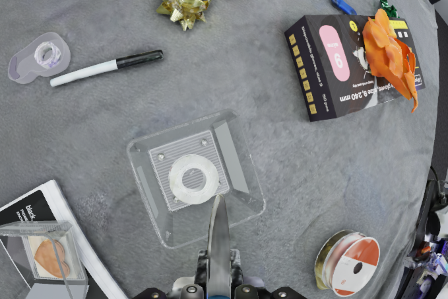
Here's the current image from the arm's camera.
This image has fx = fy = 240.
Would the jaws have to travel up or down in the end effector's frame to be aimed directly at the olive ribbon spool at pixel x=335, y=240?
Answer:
down
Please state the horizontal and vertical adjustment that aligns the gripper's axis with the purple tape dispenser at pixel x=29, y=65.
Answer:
left by 23.6 centimeters / up by 16.1 centimeters
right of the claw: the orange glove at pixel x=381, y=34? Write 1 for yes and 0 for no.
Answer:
1
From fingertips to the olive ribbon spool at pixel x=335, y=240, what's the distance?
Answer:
23.8 centimeters
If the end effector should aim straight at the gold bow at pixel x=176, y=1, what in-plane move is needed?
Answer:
left by 5.2 centimeters / up by 23.5 centimeters
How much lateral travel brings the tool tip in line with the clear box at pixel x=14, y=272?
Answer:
left by 22.8 centimeters
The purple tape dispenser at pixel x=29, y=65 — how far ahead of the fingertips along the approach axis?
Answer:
10.0 centimeters
